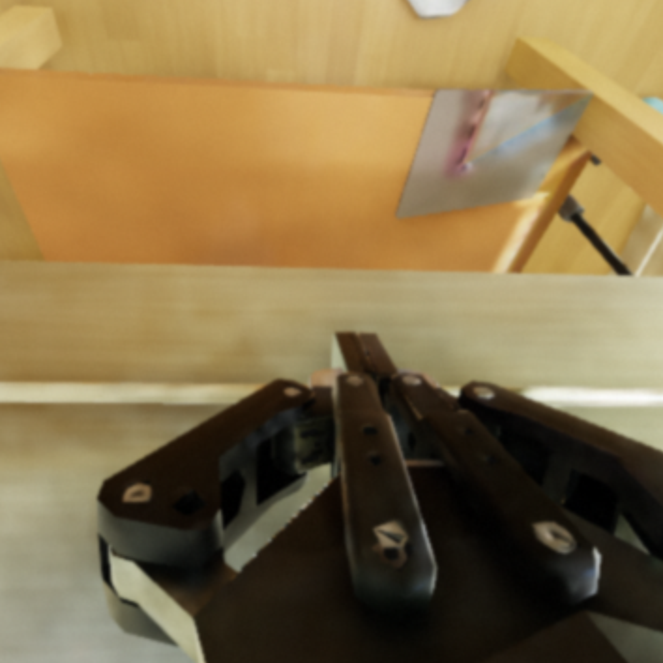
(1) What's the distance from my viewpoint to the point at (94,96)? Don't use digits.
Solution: five hundred twenty-two millimetres
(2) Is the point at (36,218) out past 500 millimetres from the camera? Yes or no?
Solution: yes
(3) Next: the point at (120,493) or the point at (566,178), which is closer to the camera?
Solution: the point at (120,493)
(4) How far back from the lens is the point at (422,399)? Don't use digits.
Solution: one hundred eighteen millimetres
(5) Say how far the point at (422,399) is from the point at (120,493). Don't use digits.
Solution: seventy-four millimetres
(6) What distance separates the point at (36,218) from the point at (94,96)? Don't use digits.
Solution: two hundred fifty-eight millimetres
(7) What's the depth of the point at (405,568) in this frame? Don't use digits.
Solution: sixty-seven millimetres
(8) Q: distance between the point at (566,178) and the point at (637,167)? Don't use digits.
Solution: one hundred eighty millimetres
